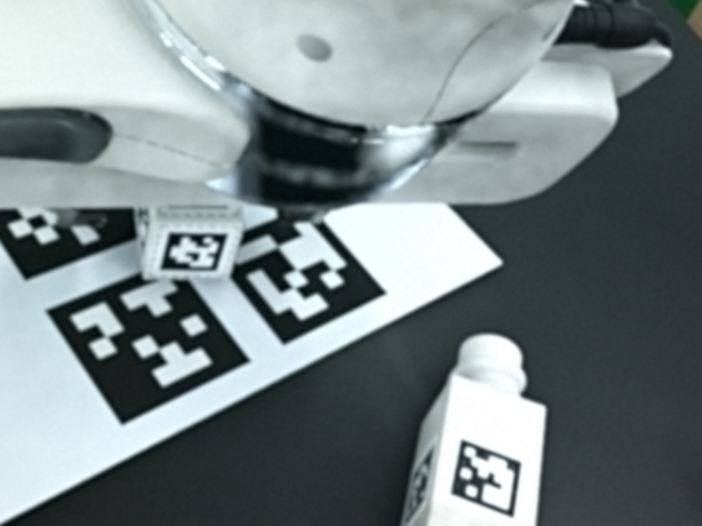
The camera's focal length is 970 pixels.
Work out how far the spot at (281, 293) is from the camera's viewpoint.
~334 millimetres

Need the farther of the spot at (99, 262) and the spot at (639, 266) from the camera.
the spot at (639, 266)

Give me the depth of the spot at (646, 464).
~333 millimetres

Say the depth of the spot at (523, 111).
~236 millimetres

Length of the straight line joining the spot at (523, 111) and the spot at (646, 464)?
~154 millimetres

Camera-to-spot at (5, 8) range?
~166 millimetres

